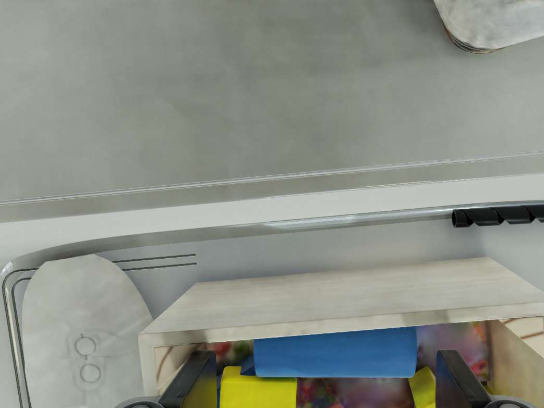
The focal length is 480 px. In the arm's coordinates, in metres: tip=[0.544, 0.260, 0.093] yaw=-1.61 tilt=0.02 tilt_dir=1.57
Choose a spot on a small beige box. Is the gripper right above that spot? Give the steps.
Small beige box: pixel (405, 285)
Spot straight below the gripper: (326, 355)
Offset right in the image ≈ 0.030 m
Offset up in the image ≈ 0.025 m
Image right, in the arm's axes = (cos(yaw), sin(yaw)) = (cos(-1.61), sin(-1.61)) = (-0.039, -0.999)
Image up, in the arm's axes = (-sin(yaw), cos(yaw)) = (0.999, -0.039)
Move = offset right × image right + offset up × image up = 0.030 × (-0.039, -0.999) + 0.025 × (0.999, -0.039) = (0.024, -0.031) m
Goal = tip + move = (0.544, 0.260) + (0.024, -0.031) = (0.568, 0.229) m
Length of the move = √(0.024² + (-0.031)²) = 0.039 m
Lined up (within 0.02 m)? 0.039 ≥ 0.02, so no
